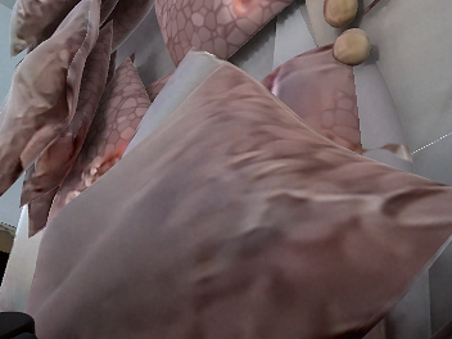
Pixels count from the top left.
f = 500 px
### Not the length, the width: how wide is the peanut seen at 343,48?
1.7 centimeters

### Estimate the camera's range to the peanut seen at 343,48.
23.6 centimeters

